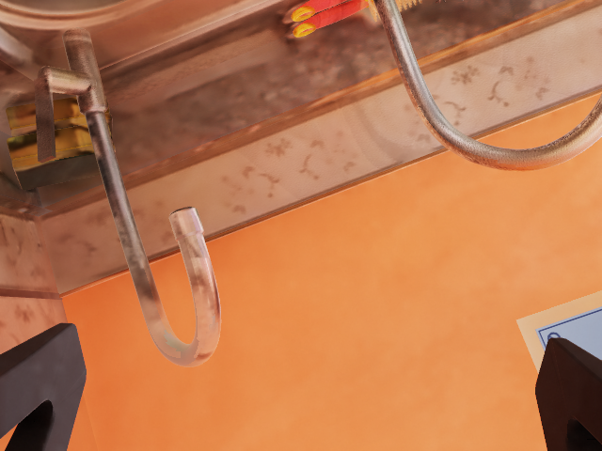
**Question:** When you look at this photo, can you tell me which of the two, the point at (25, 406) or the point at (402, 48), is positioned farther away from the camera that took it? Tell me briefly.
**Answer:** The point at (402, 48) sits farther back.

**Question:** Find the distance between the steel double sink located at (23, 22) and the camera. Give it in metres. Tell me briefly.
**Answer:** 0.561 m.

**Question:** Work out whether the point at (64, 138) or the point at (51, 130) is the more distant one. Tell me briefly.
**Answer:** The point at (64, 138).

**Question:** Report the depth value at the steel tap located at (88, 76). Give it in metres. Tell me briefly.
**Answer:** Maybe 0.577 m.

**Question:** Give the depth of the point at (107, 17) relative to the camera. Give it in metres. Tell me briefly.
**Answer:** Depth: 0.595 m.

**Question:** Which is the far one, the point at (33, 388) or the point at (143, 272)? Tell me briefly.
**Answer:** The point at (143, 272) is the more distant one.

